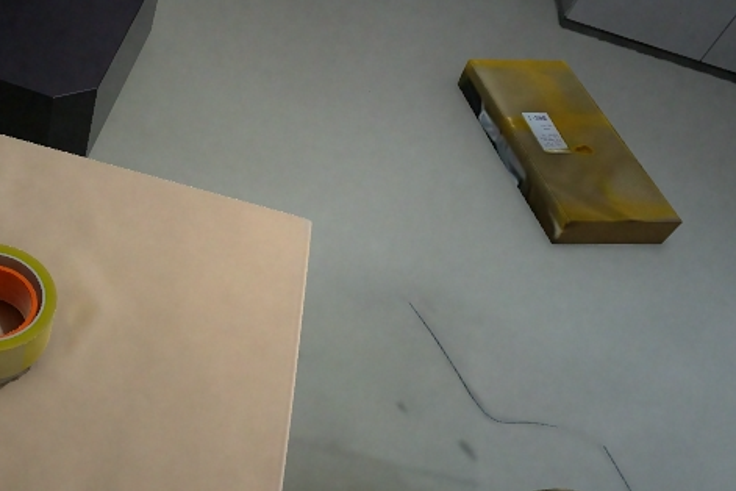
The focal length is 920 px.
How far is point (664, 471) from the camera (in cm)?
178.3
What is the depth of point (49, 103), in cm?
164.2
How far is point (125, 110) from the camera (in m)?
2.009
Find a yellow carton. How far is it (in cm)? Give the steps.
Position in the image: (514, 108)
Opposite edges: (490, 59), (625, 243)
Apparent span = √((625 - 490)² + (243 - 59)²) = 228 px
Real span ≈ 58.2 cm
Distance = focal length × real span / apparent span = 920 × 58.2 / 228 = 234.8 cm
